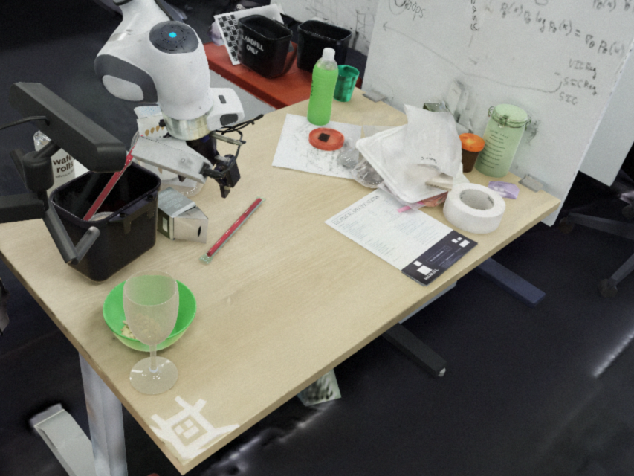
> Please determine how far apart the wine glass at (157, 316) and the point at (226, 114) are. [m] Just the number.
0.35
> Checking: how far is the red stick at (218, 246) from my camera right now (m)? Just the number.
1.35
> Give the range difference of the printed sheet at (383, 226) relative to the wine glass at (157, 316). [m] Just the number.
0.54
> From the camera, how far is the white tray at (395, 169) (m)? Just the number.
1.56
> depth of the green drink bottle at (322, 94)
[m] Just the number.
1.74
